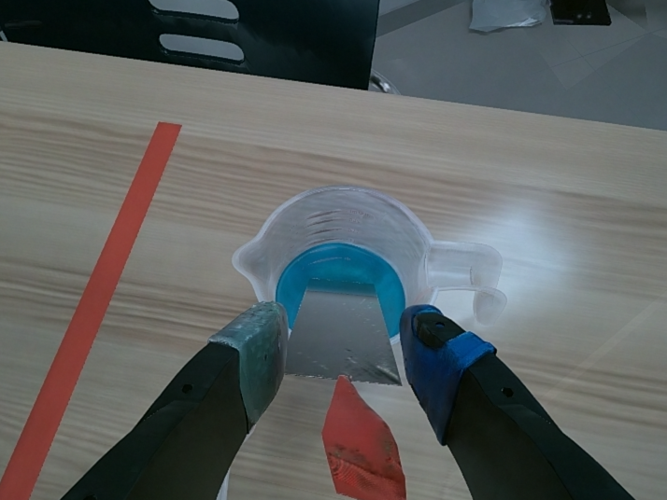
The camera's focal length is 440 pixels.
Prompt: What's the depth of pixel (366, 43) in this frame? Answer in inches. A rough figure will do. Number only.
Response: 18

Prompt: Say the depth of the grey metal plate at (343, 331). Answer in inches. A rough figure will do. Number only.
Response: 8

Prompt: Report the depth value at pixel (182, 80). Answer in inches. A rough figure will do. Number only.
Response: 15

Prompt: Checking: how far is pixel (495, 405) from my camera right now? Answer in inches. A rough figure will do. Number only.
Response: 3

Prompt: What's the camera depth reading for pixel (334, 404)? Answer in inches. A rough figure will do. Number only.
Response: 5

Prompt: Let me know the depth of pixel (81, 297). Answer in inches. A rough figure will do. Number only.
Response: 12

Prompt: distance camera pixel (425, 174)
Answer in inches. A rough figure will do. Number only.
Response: 14

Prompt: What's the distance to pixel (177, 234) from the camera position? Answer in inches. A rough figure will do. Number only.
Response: 13

